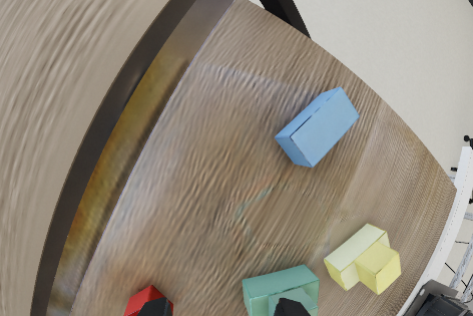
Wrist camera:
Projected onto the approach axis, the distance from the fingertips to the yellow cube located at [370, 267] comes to 4 centimetres.
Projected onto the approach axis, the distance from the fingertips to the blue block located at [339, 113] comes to 8 centimetres.
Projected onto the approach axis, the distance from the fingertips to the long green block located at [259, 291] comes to 5 centimetres.
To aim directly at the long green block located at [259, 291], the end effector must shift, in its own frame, down.
